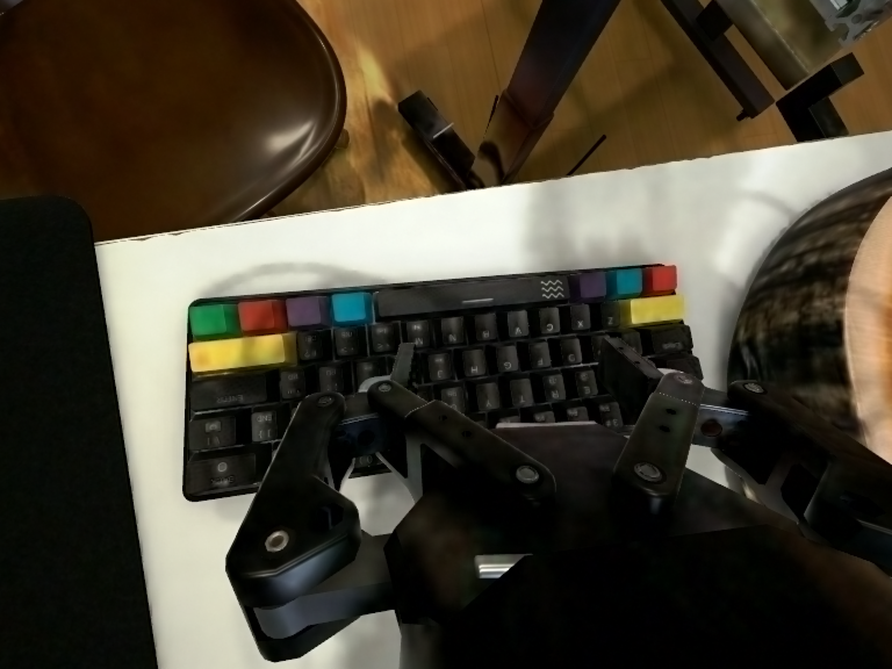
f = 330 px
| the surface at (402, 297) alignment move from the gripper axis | Left 5cm; up 2cm |
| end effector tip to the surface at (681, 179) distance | 21cm |
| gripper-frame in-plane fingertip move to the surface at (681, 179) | Right 15cm; up 8cm |
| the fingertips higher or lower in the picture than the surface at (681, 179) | Lower |
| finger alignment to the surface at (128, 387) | Left 21cm; down 3cm |
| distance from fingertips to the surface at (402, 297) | 6cm |
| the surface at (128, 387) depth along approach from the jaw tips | 1cm |
